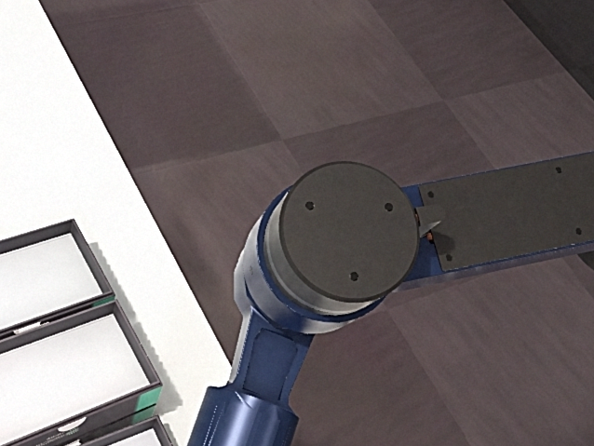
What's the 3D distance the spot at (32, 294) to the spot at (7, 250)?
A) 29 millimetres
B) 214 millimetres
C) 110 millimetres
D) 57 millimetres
D) 57 millimetres

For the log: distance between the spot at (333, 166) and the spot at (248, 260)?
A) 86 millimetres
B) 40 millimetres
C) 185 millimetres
A) 86 millimetres

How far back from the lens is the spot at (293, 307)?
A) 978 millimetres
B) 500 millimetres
B) 500 millimetres

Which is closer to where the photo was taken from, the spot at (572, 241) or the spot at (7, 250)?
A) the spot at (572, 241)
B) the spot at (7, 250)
A) the spot at (572, 241)

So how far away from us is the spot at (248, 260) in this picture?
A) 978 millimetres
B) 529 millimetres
B) 529 millimetres

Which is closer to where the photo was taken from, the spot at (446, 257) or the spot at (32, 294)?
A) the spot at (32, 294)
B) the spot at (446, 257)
B) the spot at (446, 257)

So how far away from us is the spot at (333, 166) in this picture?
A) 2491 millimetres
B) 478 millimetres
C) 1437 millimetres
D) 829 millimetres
B) 478 millimetres

